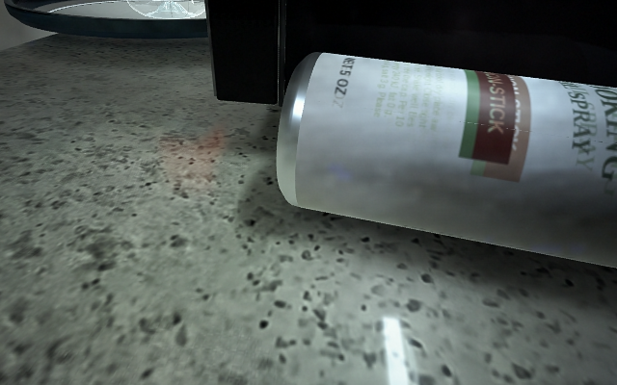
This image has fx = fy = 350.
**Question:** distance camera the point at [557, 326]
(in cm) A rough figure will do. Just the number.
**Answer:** 9

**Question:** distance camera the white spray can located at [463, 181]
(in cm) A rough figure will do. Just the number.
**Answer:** 9

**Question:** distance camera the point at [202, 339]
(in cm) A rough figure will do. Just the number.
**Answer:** 9

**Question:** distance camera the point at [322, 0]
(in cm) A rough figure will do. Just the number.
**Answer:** 12

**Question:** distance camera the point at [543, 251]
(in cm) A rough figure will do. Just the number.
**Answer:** 10

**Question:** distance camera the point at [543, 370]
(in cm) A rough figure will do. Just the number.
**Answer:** 8

